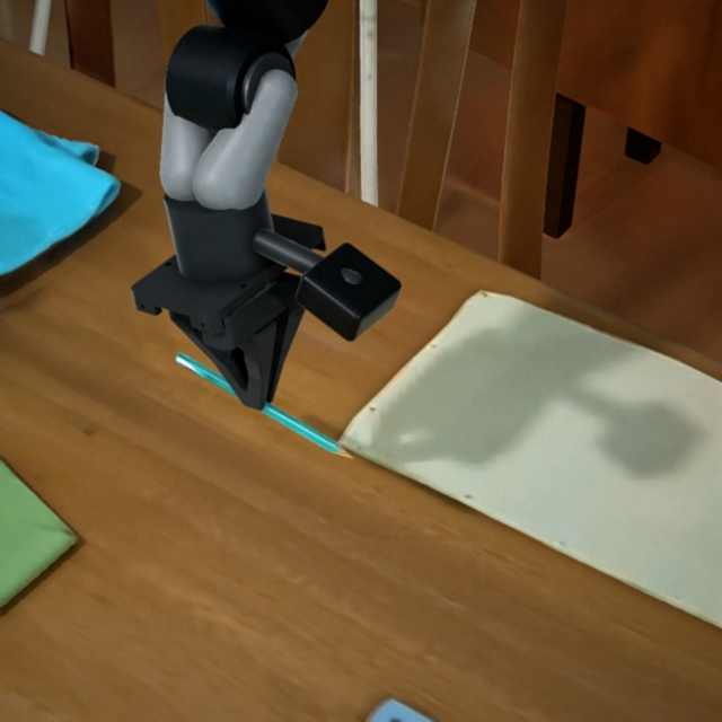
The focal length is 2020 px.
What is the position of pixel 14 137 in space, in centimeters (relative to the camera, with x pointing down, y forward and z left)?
(-16.6, 149.7, 25.8)

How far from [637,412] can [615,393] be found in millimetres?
22

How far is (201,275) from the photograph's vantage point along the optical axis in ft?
3.689

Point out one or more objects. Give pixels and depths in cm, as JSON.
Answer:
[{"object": "long white strip", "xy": [369, 112], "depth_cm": 248.0}, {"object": "teal writing utensil", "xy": [280, 416], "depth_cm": 119.1}, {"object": "chair", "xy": [526, 251], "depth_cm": 178.5}]

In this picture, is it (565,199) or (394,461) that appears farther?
(565,199)

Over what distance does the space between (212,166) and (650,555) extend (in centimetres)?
36.9

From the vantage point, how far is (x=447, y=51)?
1.655m

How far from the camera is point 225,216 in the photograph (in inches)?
43.35

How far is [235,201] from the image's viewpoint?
1.097 m

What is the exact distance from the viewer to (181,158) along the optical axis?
1.108m

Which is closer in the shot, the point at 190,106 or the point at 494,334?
the point at 190,106

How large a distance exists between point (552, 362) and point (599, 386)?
0.037 metres

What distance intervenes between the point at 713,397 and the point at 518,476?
0.151 metres

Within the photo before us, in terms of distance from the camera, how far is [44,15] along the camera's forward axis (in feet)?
8.607

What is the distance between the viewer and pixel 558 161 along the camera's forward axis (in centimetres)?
260.8

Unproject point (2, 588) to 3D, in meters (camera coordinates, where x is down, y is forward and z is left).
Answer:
(0.135, 1.195, 0.212)

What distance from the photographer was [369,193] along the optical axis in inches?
99.29

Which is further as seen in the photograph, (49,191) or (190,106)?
(49,191)
